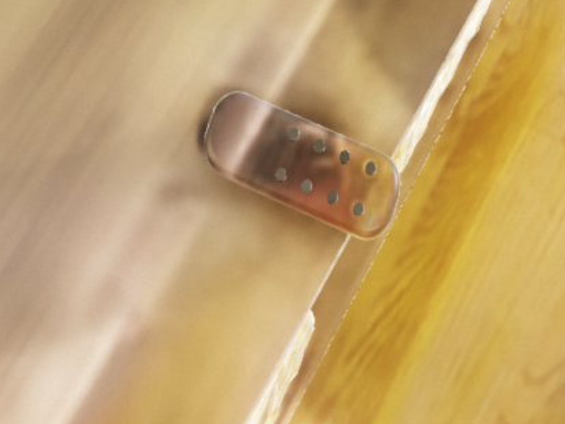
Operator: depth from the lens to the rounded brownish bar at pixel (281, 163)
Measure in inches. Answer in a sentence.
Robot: The scene depth at the rounded brownish bar at pixel (281, 163) is 12 inches.
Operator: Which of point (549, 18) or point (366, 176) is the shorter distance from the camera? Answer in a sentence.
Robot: Between point (549, 18) and point (366, 176), the one that comes first in depth is point (366, 176).
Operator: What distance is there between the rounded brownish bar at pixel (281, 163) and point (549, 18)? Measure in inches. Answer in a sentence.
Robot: The rounded brownish bar at pixel (281, 163) and point (549, 18) are 23 inches apart.
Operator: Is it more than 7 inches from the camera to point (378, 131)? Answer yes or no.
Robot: yes
